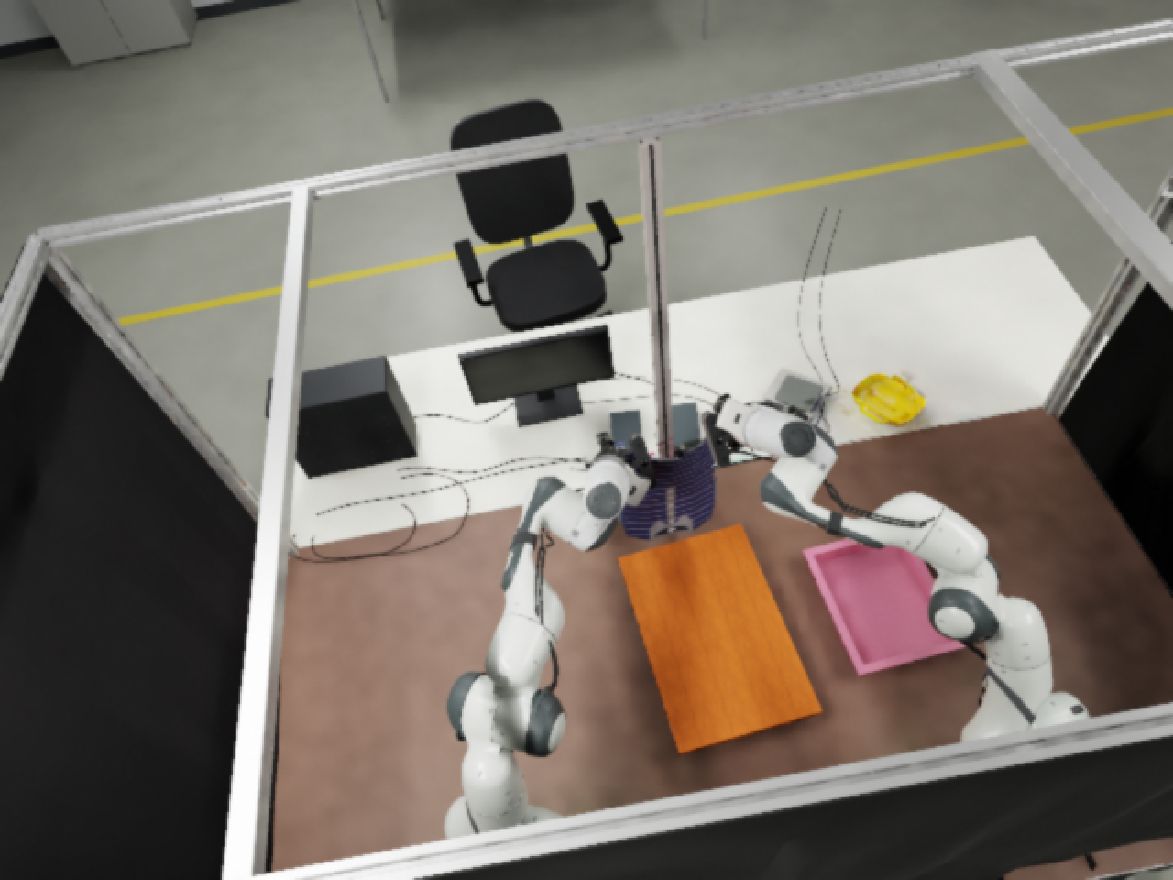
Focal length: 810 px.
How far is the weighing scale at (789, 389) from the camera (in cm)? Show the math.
True span ≈ 17.7 cm
Endpoints: (771, 381), (822, 405)
Span in pixels = √((822 - 771)² + (405 - 381)²) = 56 px
Depth = focal length · true span / span in pixels = 810 · 17.7 / 56 = 256.0 cm
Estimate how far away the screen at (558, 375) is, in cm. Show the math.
True span ≈ 46.6 cm
Endpoints: (471, 393), (613, 365)
Span in pixels = √((613 - 471)² + (393 - 365)²) = 145 px
Depth = focal length · true span / span in pixels = 810 · 46.6 / 145 = 260.3 cm
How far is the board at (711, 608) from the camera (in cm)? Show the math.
True span ≈ 54.8 cm
Endpoints: (689, 537), (751, 735)
Span in pixels = √((751 - 689)² + (735 - 537)²) = 207 px
Depth = focal length · true span / span in pixels = 810 · 54.8 / 207 = 214.4 cm
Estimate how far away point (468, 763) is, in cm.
141.5
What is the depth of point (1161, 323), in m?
2.001
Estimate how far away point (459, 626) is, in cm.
227.2
